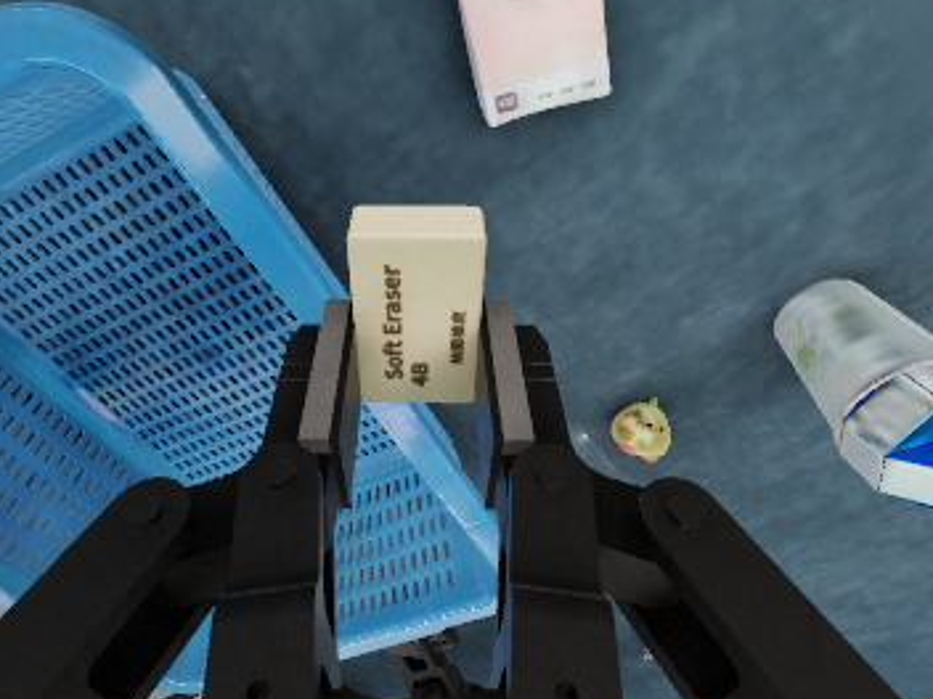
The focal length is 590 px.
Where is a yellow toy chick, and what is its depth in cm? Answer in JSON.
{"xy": [648, 422], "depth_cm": 36.5}
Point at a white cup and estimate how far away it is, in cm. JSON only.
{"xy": [836, 329], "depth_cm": 30.5}
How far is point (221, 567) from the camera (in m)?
0.090
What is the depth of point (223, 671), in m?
0.066
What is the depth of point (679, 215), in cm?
30.8
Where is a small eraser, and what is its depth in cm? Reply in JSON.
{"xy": [412, 356], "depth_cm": 12.0}
